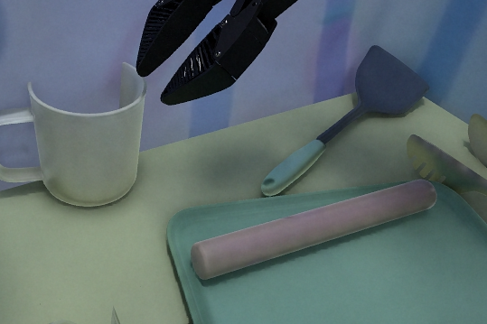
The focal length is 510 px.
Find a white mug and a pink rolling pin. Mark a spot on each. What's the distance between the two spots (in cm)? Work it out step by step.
White mug: at (107, 142), depth ≈ 42.1 cm
Pink rolling pin: at (277, 241), depth ≈ 42.3 cm
Offset in the image plane ≈ 16.2 cm
Depth offset = 42.3 - 42.1 = 0.2 cm
Distance = sqrt(offset in the image plane^2 + depth offset^2) = sqrt(16.2^2 + 0.2^2) = 16.2 cm
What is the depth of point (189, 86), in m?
0.362
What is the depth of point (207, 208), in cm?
46.8
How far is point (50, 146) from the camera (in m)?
0.426
